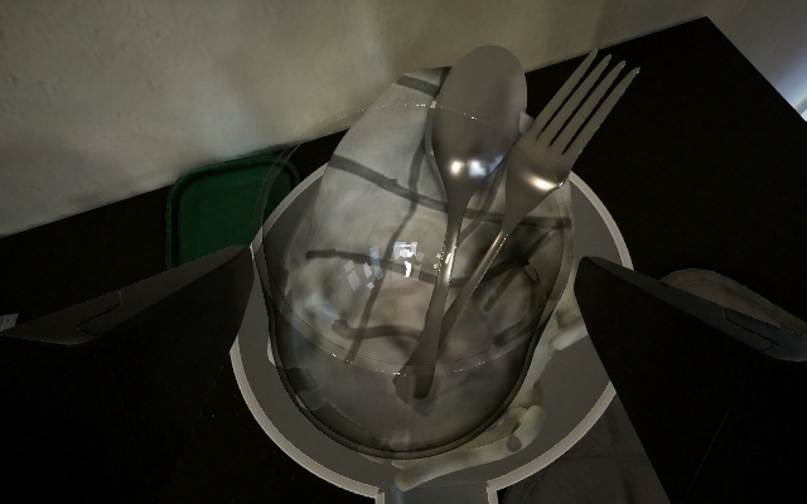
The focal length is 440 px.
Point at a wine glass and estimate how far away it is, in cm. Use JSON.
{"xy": [391, 222], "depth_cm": 18.1}
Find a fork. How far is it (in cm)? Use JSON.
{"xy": [563, 166], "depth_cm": 15.5}
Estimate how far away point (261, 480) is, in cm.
23.4
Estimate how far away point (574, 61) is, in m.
0.343
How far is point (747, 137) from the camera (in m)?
0.309
